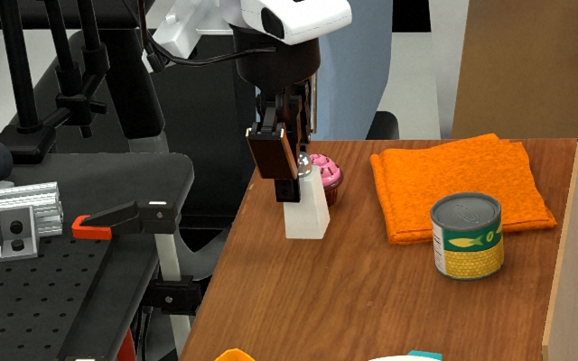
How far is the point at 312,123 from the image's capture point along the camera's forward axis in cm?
186.6

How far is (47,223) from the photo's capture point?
197.5 cm

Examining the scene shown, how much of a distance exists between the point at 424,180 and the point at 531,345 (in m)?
0.288

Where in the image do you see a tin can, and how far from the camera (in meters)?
[468, 254], 1.806 meters

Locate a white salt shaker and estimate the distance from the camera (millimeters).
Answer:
(308, 222), 1858 millimeters

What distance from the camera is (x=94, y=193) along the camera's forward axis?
2075 mm

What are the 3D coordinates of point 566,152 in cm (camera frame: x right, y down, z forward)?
(27.6, -2.7, 200.4)

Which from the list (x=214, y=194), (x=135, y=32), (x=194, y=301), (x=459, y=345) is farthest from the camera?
(x=214, y=194)

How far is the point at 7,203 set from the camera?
1969 millimetres

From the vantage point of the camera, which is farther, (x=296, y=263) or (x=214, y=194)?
(x=214, y=194)

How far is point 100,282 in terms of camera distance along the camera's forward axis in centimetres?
192.4

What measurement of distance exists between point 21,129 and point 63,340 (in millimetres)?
402

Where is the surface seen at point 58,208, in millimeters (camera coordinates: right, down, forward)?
(-226, 28, 1981)

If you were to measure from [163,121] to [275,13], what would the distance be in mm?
865

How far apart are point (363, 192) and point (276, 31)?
0.321m

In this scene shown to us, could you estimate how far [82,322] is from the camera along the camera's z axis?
1.866 meters

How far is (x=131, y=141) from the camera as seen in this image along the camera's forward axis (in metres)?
2.551

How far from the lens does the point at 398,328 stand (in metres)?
1.769
